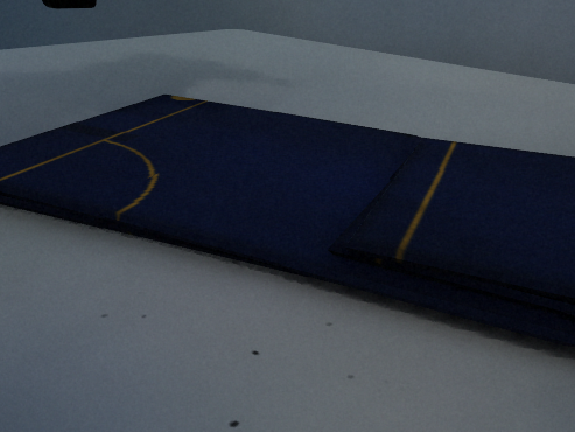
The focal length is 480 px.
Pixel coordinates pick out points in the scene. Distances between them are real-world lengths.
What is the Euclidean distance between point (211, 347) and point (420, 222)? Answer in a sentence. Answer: Point (211, 347) and point (420, 222) sit about 7.2 cm from each other.
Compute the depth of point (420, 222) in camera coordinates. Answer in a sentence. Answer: Point (420, 222) lies at roughly 14.5 cm from the camera.
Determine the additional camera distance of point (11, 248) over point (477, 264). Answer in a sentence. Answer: Relative to point (477, 264), point (11, 248) is further back by 4.3 cm.
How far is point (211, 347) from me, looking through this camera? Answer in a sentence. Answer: The camera's distance to point (211, 347) comes out to 12.2 cm.
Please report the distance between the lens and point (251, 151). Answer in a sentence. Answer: From where the picture was taken, point (251, 151) is about 22.3 cm away.
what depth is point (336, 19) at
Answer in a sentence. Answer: The camera's distance to point (336, 19) comes out to 58.7 cm.
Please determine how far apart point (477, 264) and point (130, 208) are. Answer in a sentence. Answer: Going straight from point (477, 264) to point (130, 208) covers 11.6 cm.
